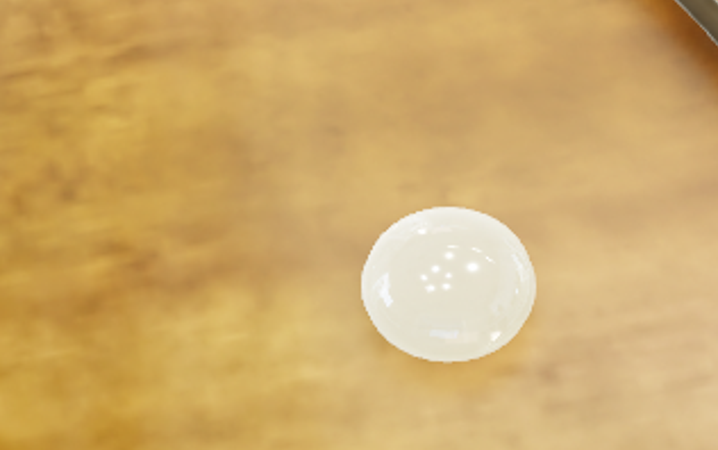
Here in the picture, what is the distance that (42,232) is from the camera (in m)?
0.522

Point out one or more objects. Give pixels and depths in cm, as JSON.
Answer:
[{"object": "glass pebble", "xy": [473, 285], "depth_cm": 50.3}]

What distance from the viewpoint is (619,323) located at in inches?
20.20

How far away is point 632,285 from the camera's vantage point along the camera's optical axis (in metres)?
0.517

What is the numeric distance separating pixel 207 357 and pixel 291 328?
0.011m

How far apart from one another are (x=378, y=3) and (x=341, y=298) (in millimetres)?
49

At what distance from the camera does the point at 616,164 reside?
20.79 inches

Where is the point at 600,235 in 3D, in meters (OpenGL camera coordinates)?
(0.031, -0.001, -0.521)

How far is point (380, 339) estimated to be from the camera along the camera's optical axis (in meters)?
0.512

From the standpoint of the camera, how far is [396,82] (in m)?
0.536

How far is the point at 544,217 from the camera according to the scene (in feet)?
1.716

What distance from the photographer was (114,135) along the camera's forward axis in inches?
20.92

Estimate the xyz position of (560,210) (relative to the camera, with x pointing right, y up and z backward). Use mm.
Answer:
(26, 2, -524)
